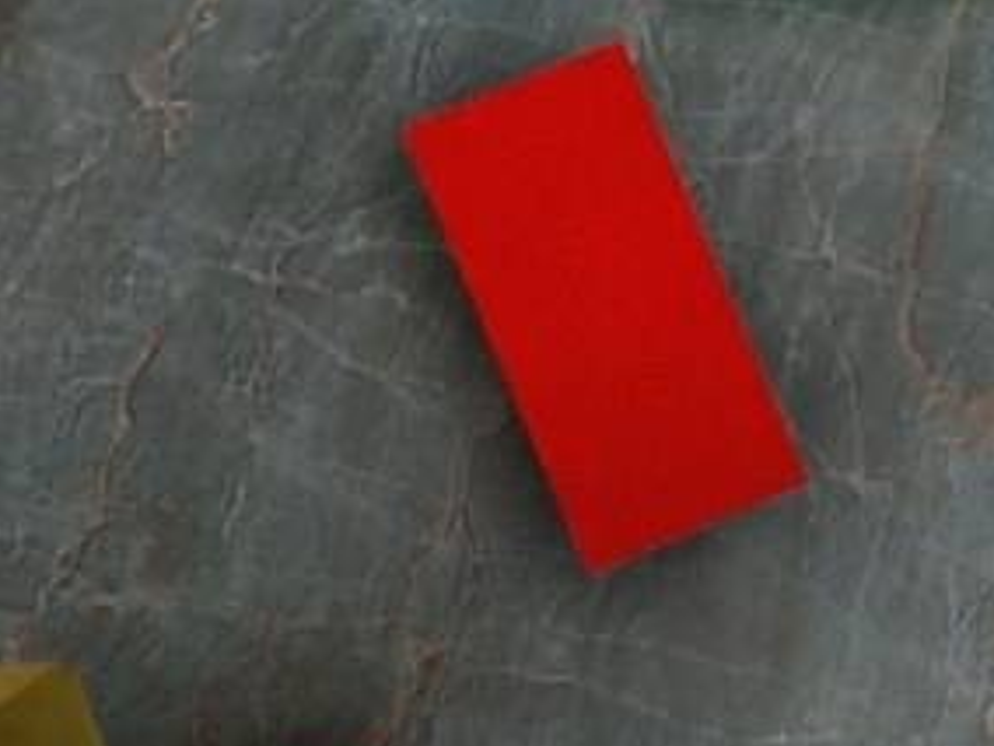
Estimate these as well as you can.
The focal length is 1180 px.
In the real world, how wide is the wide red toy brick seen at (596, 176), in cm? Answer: 3.1
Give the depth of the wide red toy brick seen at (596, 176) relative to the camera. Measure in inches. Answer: 6.1
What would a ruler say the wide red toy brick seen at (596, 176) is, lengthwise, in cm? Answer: 6.4
